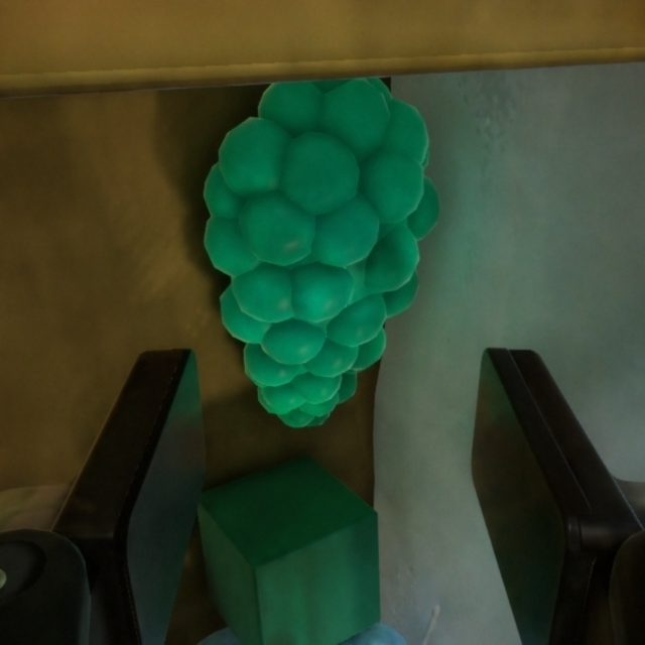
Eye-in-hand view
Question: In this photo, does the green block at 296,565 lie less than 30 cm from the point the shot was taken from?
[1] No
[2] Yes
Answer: 2

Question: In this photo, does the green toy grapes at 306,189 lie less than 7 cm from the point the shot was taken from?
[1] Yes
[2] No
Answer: 2

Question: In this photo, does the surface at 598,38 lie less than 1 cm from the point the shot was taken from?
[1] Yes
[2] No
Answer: 2

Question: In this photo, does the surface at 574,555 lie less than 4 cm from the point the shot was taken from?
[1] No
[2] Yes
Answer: 1

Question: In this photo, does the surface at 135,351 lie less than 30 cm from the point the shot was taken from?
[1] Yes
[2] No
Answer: 1

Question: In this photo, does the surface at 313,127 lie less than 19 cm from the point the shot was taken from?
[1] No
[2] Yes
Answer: 2

